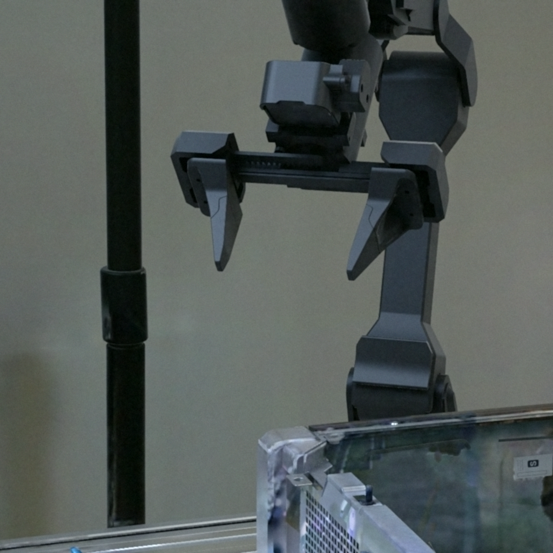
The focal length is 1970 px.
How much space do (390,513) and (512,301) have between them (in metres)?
1.224

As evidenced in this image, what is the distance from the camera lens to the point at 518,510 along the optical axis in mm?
1499

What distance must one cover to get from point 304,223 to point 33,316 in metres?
0.340

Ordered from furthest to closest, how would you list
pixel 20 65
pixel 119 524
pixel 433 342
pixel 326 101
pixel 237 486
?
1. pixel 237 486
2. pixel 20 65
3. pixel 119 524
4. pixel 433 342
5. pixel 326 101

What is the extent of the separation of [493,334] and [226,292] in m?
0.356

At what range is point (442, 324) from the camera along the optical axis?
2.419 meters

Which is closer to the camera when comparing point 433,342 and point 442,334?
point 433,342

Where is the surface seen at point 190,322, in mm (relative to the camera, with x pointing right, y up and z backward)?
(-101, -54, -2312)

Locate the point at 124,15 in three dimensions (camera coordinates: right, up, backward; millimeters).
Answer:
(-130, 223, -1681)

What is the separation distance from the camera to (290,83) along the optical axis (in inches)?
51.11

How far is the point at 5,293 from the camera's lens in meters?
2.233

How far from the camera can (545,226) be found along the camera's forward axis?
243.6 cm

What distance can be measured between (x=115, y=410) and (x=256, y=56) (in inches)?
25.37

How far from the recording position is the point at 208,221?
7.521ft

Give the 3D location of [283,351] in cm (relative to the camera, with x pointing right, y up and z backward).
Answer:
(0.9, -9.0, -235.8)

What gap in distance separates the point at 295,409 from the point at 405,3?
1.043 m

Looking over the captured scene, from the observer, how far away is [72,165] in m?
2.226

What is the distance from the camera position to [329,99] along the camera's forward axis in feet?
4.254

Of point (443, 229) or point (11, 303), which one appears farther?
point (443, 229)

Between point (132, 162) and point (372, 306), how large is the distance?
728 millimetres

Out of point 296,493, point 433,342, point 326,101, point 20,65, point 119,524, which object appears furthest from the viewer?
point 20,65

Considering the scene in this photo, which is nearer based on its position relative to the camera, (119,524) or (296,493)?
(296,493)

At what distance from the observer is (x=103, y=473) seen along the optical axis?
7.604ft
